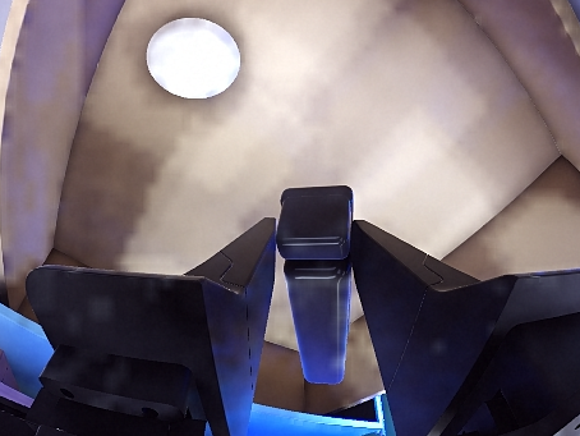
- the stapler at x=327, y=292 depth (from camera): 10.5 centimeters
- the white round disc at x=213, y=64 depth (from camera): 16.0 centimeters
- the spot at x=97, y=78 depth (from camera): 18.1 centimeters
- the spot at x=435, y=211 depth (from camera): 25.9 centimeters
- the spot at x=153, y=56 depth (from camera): 15.5 centimeters
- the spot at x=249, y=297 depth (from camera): 6.3 centimeters
